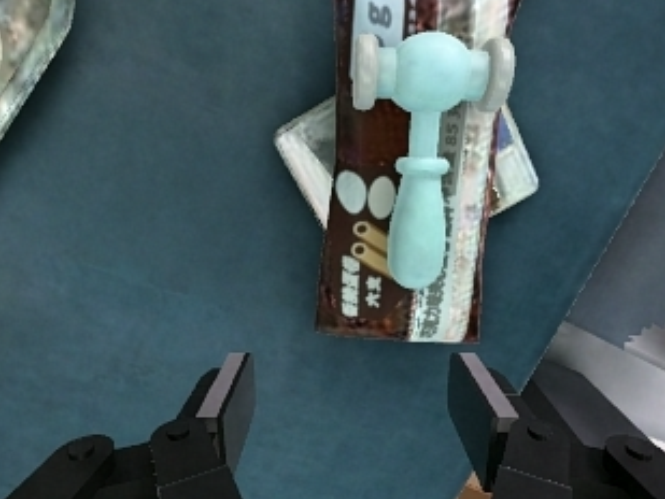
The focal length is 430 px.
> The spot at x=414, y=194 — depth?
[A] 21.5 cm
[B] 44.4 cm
A
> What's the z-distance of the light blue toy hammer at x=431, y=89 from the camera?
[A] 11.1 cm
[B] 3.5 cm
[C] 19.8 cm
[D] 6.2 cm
C
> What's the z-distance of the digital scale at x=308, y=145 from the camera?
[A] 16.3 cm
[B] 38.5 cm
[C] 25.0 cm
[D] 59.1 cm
C
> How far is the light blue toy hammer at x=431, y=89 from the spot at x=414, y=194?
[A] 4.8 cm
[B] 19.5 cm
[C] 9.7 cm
A
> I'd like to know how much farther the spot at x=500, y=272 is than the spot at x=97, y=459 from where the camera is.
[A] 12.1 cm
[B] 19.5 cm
B
